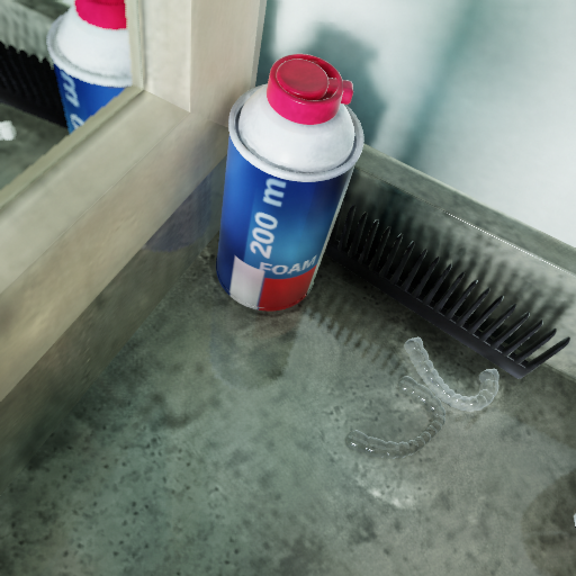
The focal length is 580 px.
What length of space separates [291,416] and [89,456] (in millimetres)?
106

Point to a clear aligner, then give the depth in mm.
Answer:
(365,446), 310 mm

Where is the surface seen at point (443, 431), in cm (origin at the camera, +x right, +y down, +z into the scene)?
(8.8, 8.1, 32.9)

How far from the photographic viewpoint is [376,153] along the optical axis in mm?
334

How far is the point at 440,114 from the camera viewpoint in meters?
0.300

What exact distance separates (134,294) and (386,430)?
0.156 m

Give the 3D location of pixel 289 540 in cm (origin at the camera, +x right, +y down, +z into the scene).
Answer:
(0.1, 12.3, 28.4)

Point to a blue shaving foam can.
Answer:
[306, 176]

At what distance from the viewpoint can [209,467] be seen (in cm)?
29.7

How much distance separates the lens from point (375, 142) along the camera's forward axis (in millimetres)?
333

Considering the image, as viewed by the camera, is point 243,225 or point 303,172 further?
point 243,225

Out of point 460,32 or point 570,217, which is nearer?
point 460,32

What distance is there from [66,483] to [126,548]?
4.3cm

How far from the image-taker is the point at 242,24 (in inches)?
9.98

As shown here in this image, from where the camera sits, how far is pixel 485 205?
0.325 m

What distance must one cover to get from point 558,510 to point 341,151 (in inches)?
8.84

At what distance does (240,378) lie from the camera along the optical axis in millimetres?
327

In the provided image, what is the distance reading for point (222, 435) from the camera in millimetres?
307

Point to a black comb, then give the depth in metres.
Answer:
(420, 300), 0.354 metres

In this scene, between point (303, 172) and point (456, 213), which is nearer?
point (303, 172)
